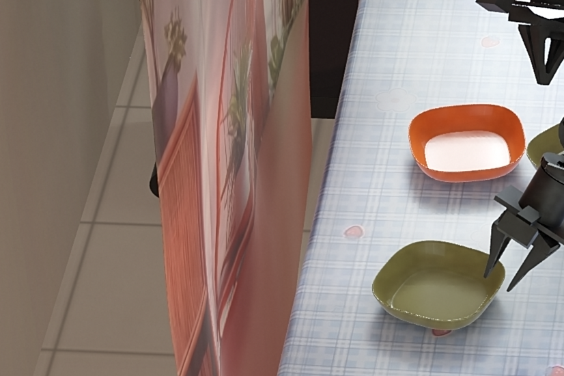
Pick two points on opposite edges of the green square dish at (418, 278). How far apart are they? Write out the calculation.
True span ≈ 13.8 cm
Edge pixels: (382, 267), (492, 300)
Apparent span = √((492 − 382)² + (300 − 267)²) = 115 px
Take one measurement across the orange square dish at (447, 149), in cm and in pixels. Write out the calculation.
True span ≈ 14.6 cm
Edge pixels: (410, 148), (525, 137)
Apparent span = √((525 − 410)² + (148 − 137)²) = 116 px
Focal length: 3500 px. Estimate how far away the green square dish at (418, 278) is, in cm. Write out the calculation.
Distance from the camera = focal length × true span / apparent span = 3500 × 13.8 / 115 = 420.0 cm
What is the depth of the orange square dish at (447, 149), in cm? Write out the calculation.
Distance from the camera = focal length × true span / apparent span = 3500 × 14.6 / 116 = 440.5 cm
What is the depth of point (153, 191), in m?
5.17
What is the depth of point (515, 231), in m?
4.00
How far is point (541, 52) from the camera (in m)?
4.36
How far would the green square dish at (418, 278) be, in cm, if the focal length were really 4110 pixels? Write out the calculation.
Distance from the camera = focal length × true span / apparent span = 4110 × 13.8 / 115 = 493.2 cm
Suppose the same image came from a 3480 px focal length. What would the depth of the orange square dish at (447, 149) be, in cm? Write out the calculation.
Distance from the camera = focal length × true span / apparent span = 3480 × 14.6 / 116 = 438.0 cm
